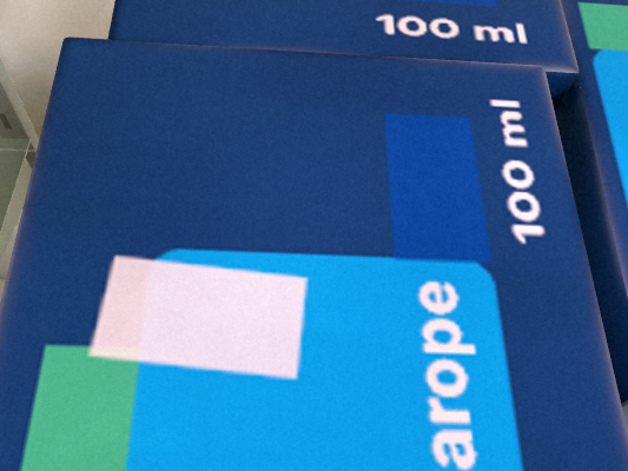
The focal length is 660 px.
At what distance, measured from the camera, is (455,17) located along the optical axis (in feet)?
0.30

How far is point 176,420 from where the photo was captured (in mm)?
63

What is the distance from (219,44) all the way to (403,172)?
0.03 meters

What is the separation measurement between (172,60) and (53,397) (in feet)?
0.14

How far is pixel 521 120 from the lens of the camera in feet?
0.28

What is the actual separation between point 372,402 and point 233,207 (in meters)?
0.03

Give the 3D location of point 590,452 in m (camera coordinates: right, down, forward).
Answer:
(0.027, 0.021, 0.065)

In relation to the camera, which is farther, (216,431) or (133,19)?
(133,19)

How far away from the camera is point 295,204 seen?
0.07 meters

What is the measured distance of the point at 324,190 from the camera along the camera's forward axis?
0.08 m

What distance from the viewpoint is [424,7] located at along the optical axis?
93 millimetres

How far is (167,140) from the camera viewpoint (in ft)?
0.26

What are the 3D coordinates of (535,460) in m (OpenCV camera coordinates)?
(0.021, 0.022, 0.064)

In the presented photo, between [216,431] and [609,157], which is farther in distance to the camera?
[609,157]

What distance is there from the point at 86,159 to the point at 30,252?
0.042ft

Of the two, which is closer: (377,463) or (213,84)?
(377,463)

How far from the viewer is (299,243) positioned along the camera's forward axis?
0.239ft

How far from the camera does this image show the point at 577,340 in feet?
0.23

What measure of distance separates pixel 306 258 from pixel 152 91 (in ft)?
0.10

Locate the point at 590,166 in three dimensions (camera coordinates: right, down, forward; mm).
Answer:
(35, -9, 85)
